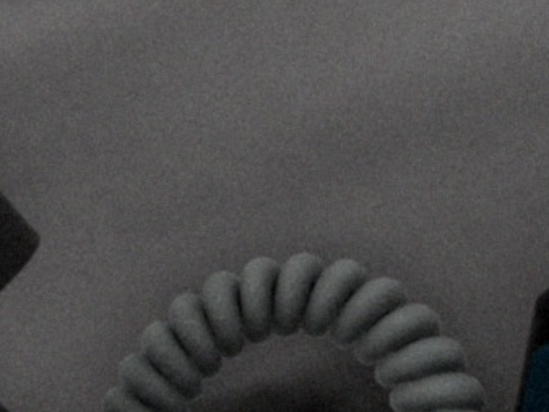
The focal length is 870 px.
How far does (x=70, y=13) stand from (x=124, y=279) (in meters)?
0.053

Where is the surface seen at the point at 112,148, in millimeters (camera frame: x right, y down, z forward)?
(-27, -10, 147)

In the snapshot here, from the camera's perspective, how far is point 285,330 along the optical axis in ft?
0.353

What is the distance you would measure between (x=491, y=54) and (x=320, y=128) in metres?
0.031

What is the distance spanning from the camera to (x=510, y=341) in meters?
0.127

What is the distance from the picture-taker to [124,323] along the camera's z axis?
135mm

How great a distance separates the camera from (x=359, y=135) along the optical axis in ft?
0.466

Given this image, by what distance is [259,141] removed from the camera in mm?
144

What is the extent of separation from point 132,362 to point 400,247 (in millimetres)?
48

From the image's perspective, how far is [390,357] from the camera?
10.3 centimetres

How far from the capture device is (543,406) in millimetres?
85

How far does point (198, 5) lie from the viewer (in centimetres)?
15.6

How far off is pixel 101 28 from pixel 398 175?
6.1 cm

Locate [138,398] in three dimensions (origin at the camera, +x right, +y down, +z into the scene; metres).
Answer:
(-0.017, 0.024, 0.110)

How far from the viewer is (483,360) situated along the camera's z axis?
12.6 cm

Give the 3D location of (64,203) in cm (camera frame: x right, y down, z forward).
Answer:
(-3.5, 0.0, 14.4)
